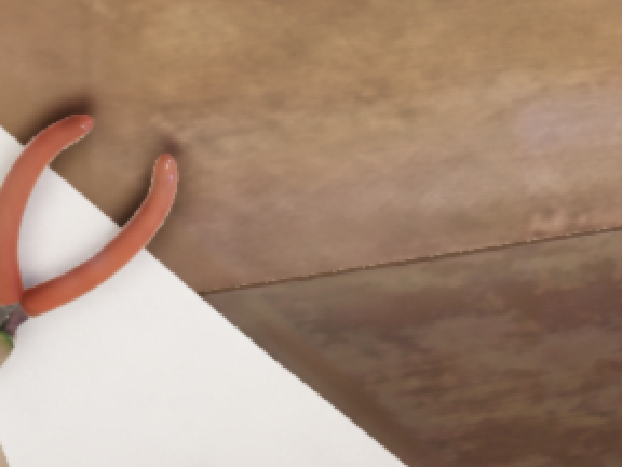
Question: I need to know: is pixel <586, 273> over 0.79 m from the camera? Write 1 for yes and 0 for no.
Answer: 0

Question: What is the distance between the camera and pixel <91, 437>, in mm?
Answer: about 417 mm

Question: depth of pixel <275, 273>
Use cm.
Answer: about 37.4 cm

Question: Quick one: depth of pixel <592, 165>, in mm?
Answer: about 351 mm

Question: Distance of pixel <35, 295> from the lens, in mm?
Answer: about 362 mm

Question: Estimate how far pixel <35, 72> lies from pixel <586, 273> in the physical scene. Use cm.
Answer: about 21.0 cm

